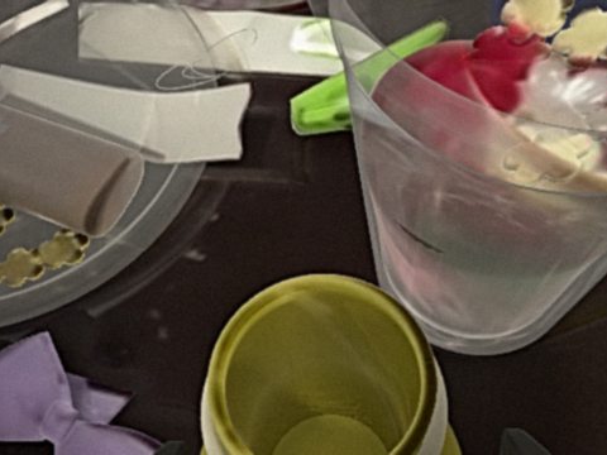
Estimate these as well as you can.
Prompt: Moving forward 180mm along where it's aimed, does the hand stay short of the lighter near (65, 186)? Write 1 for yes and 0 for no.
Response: 0

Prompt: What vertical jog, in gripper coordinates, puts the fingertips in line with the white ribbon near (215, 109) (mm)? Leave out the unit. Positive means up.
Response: 28

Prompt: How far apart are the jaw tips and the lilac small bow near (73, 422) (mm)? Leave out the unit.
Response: 71

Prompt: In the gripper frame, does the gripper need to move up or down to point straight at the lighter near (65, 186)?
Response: up

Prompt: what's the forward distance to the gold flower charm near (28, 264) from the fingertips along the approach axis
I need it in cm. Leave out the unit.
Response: 6.6

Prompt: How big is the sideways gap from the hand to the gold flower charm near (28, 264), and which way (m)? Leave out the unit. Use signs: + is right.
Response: -0.074

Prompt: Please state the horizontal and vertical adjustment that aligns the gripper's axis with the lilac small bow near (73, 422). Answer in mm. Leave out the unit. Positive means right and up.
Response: [-57, -23]

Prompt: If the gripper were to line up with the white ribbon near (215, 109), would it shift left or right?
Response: left

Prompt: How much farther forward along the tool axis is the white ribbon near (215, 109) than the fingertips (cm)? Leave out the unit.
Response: 9.5

